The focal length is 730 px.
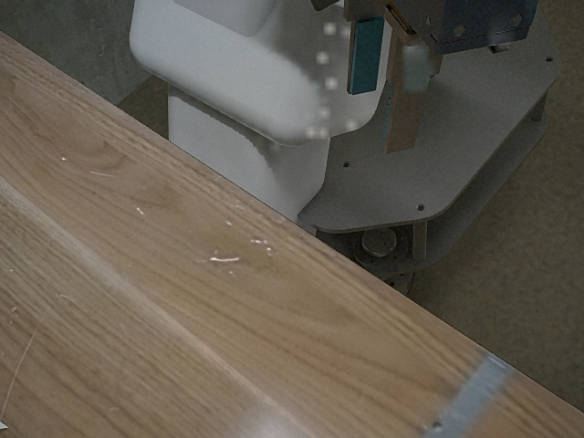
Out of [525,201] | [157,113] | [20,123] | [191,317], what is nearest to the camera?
[191,317]

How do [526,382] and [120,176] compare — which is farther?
[120,176]

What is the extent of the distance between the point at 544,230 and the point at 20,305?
3.964 feet

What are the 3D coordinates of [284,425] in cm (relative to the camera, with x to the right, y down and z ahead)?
(-0.5, 12.7, 45.1)

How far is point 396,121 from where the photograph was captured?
1.258ft

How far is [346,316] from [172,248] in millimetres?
140

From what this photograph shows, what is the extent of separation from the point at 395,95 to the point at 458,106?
0.839 metres

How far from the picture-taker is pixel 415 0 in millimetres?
298

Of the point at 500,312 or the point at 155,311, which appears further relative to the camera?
the point at 500,312

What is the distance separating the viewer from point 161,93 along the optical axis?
6.127ft

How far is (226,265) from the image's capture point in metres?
0.521

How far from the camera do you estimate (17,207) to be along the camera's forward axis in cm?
57.6

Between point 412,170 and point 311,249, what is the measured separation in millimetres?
625

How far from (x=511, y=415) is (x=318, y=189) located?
70.0 cm

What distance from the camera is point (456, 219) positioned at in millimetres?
1222

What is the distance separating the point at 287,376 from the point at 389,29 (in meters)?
0.558

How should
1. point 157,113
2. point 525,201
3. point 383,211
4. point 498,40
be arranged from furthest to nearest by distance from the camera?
point 157,113, point 525,201, point 383,211, point 498,40

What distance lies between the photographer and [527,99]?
1162 millimetres

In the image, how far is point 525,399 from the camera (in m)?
0.441

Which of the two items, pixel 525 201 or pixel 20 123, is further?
pixel 525 201

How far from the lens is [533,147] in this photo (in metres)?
1.286

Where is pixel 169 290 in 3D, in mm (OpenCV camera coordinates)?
(-86, 50, 516)

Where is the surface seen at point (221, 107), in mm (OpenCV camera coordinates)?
(-89, -140, 918)
